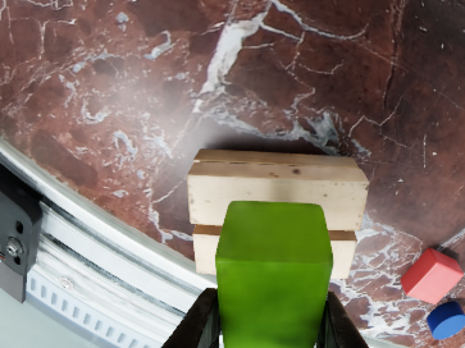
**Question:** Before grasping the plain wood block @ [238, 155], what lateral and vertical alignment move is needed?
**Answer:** Left: 16 mm, up: 21 mm

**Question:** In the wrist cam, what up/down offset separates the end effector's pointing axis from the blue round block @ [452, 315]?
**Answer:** Down: 96 mm

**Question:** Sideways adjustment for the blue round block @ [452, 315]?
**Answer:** Right: 132 mm

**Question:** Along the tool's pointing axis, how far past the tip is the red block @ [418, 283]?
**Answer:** Roughly 51 mm

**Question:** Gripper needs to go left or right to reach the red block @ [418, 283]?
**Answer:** Right

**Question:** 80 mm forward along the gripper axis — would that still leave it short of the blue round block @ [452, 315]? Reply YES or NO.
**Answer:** NO

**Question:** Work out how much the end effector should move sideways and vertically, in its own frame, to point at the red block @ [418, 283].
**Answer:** Right: 89 mm, down: 56 mm

